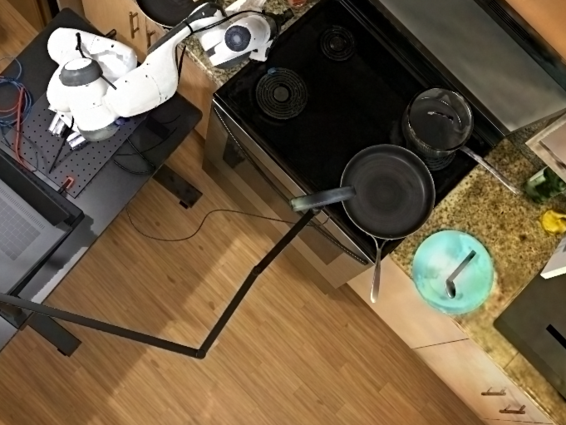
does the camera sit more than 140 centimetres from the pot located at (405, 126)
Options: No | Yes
Yes
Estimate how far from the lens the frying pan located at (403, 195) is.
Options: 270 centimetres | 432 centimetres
270 centimetres
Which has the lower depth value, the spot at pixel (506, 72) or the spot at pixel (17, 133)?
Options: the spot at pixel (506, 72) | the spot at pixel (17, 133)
the spot at pixel (506, 72)
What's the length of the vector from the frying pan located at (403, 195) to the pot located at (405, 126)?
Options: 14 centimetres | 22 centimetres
22 centimetres
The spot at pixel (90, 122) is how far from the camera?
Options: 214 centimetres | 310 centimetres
214 centimetres
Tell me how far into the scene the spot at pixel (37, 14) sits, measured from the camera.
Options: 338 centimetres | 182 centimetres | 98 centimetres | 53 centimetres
338 centimetres
